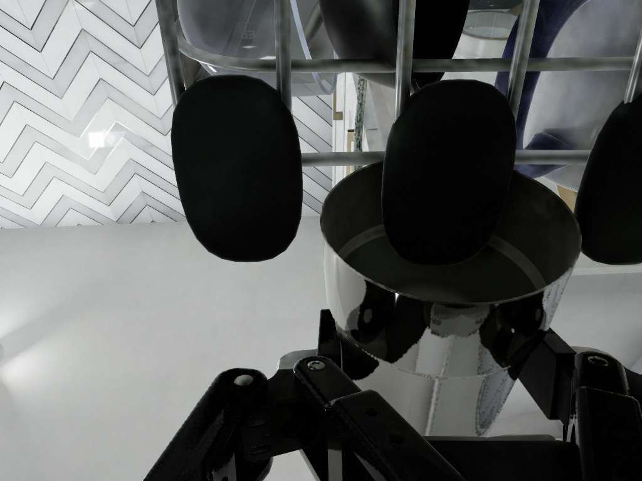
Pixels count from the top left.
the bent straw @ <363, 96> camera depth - 42.8 cm
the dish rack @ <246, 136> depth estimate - 12.5 cm
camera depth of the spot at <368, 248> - 16.7 cm
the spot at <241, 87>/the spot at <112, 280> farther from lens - The spot at <112, 280>
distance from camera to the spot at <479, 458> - 9.0 cm
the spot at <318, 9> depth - 19.1 cm
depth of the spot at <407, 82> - 11.9 cm
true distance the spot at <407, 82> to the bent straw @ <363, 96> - 32.4 cm
